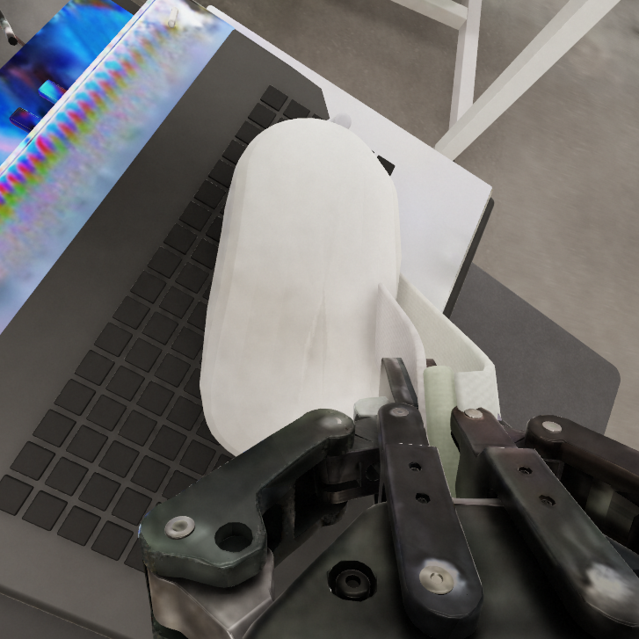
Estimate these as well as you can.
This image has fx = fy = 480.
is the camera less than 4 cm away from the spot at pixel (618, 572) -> no
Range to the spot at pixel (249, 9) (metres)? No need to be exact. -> 1.43 m
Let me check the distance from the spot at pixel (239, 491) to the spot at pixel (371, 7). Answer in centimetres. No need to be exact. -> 183 cm
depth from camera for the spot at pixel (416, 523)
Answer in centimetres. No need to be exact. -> 8 cm
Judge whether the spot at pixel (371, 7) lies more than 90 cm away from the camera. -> yes
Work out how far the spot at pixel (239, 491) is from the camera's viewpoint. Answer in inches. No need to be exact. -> 4 in
